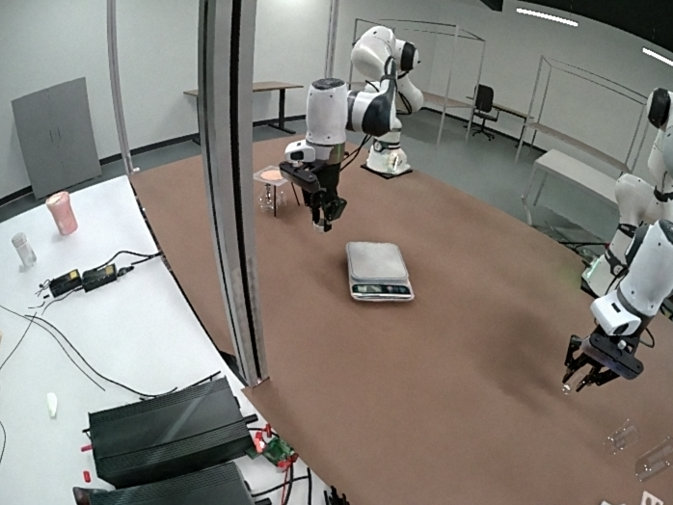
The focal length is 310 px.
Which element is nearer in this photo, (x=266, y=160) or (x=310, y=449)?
(x=310, y=449)

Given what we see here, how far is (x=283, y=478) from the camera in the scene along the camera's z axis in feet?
1.266

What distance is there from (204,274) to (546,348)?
34.39 inches

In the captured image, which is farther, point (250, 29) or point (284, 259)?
point (284, 259)

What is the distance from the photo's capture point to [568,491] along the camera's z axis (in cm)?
33.3

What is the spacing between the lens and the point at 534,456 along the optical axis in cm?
40.6

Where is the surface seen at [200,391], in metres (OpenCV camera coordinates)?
(-0.216, 0.224, 0.429)

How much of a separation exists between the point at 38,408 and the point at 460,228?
4.241ft

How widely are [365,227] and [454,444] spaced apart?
2.242 ft

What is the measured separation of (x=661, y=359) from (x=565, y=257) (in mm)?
544

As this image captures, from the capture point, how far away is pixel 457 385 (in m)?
0.544

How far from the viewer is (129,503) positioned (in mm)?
257

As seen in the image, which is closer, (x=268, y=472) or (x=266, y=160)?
(x=268, y=472)

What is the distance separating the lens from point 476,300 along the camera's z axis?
746 millimetres

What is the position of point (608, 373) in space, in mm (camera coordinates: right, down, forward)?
(523, 234, 402)

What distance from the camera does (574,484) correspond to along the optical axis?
0.342 m

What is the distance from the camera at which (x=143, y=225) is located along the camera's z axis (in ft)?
2.896

